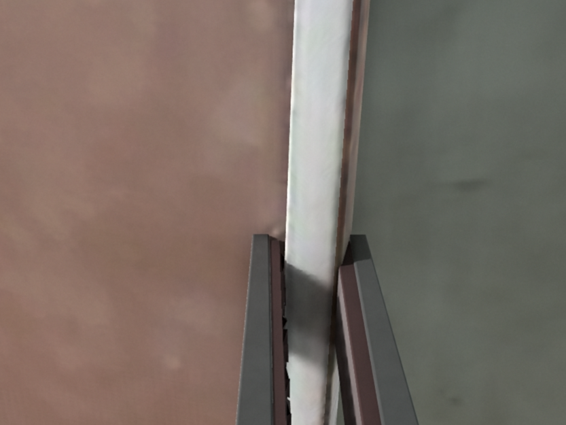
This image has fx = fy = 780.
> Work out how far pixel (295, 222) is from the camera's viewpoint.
The camera is 15.2 centimetres from pixel (295, 222).
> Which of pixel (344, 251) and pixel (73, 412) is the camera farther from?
Pixel (73, 412), I'd say.
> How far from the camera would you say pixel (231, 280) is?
Estimated at 17.2 centimetres.
